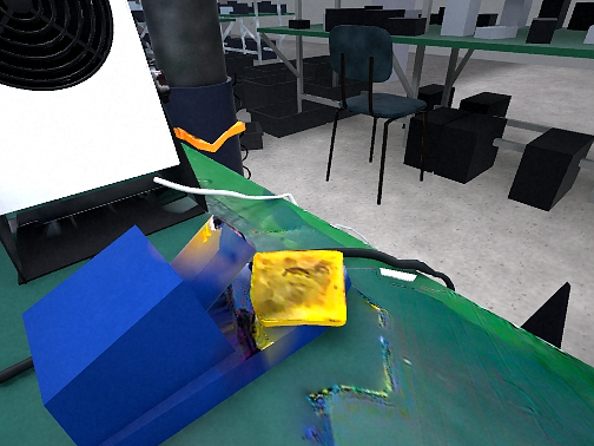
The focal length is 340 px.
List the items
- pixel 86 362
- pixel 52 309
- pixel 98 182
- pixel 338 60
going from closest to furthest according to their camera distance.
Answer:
1. pixel 86 362
2. pixel 52 309
3. pixel 98 182
4. pixel 338 60

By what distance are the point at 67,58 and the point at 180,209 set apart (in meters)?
0.147

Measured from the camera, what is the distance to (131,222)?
320 mm

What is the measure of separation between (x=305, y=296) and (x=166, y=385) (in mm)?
86

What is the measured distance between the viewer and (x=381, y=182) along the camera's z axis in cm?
179.6

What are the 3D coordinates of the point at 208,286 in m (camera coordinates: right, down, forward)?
(-0.042, 0.030, 0.162)

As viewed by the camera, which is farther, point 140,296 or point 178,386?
point 178,386

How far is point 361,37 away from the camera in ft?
4.960

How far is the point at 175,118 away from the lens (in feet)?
2.673

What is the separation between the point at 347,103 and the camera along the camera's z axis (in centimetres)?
183.1

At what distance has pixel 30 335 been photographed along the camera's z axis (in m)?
0.147

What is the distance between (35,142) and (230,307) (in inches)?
7.54

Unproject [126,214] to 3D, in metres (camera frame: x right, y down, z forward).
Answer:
(-0.165, -0.009, 0.332)

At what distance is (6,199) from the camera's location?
0.249 meters

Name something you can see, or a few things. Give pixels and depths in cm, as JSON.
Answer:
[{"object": "white cable", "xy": [171, 184], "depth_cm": 29.2}, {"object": "orange strap", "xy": [179, 132], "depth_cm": 30.9}, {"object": "blue block", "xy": [109, 335], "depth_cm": 13.2}, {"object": "yellow sponge", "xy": [315, 277], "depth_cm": 22.0}, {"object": "black cable", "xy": [411, 264], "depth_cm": 24.4}]

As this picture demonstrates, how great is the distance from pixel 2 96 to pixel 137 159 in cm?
9.1

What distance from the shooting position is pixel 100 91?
0.270 meters

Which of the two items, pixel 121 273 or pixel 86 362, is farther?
pixel 121 273
